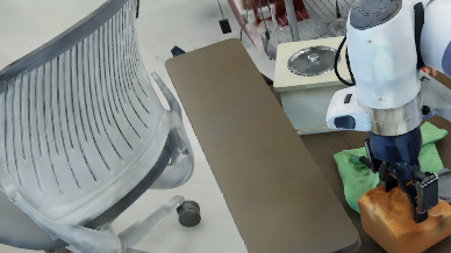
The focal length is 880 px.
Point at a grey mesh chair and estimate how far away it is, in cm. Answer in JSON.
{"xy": [59, 143], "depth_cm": 177.1}
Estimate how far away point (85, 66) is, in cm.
170.7
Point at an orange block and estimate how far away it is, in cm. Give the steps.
Location: (387, 210)
Edge pixels: (390, 190), (427, 249)
Size in the image = √((427 − 390)² + (249 − 190)²) = 70 px
Actual size ≈ 10.4 cm
Depth = focal length × actual size ÷ size in the image = 880 × 10.4 ÷ 70 = 130.7 cm
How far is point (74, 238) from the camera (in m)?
1.812
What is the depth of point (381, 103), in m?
1.140
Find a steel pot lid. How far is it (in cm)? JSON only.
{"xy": [316, 62], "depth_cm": 157.5}
